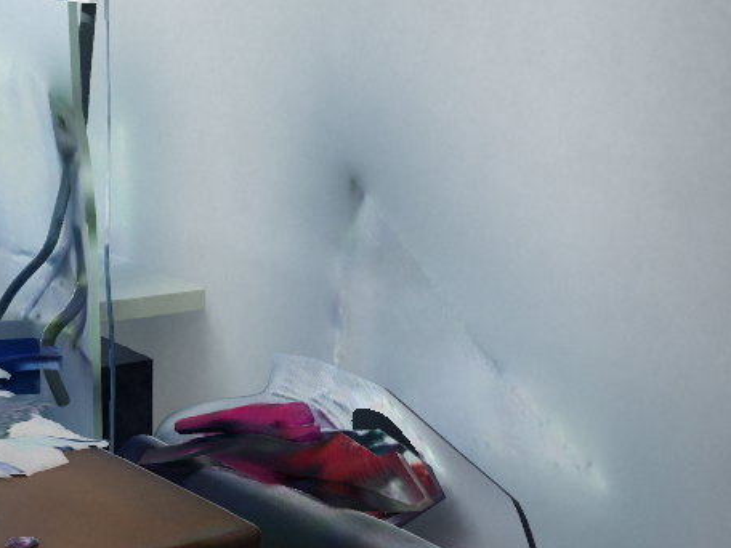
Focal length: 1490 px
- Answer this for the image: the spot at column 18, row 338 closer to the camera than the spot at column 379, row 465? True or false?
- False
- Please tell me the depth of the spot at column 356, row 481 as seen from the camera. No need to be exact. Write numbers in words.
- One hundred seventy-seven centimetres
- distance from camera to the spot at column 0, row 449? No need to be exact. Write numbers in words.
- One hundred seventy-one centimetres
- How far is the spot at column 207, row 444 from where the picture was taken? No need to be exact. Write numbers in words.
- One hundred ninety-nine centimetres
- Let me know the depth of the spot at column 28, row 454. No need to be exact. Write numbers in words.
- One hundred seventy-three centimetres
